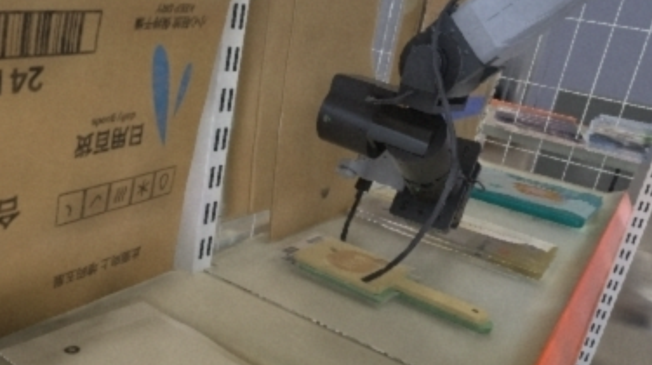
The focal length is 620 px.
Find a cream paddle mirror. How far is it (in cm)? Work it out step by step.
Pixel: (345, 261)
Endpoints: (290, 240), (488, 318)
Size in pixels = sqrt((488 - 290)**2 + (318 - 240)**2) = 213 px
Physical size ~ 20.0 cm
Distance = focal length * physical size / size in pixels = 620 * 20.0 / 213 = 58.2 cm
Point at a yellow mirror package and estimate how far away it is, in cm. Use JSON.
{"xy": [496, 232], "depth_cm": 69.9}
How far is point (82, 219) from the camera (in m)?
0.421
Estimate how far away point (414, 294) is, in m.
0.564
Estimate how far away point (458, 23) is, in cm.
51.1
